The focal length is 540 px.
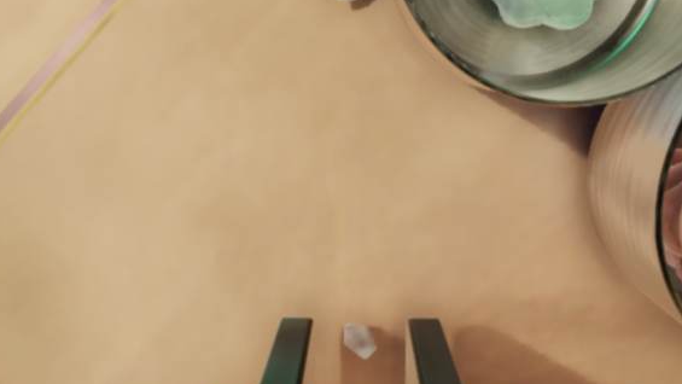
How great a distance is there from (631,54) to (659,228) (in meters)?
0.038

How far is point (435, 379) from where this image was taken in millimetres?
89

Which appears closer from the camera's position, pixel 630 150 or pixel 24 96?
pixel 630 150

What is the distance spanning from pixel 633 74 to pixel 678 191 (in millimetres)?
23

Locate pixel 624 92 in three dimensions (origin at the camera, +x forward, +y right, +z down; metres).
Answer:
(0.088, 0.047, -0.016)

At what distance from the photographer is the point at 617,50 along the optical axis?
0.113 metres

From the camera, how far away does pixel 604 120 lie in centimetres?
11.3

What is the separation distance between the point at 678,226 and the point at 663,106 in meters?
0.021

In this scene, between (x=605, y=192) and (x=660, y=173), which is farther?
(x=605, y=192)

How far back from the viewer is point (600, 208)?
11.2cm

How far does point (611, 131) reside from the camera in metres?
0.108

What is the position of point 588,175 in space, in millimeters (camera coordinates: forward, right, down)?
(116, 54, -4)

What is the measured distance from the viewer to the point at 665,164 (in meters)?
0.086

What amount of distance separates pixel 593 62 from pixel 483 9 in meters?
0.026

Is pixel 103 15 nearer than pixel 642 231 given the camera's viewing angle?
No

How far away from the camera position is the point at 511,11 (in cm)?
10.3

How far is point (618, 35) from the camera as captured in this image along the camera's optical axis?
11.3 centimetres
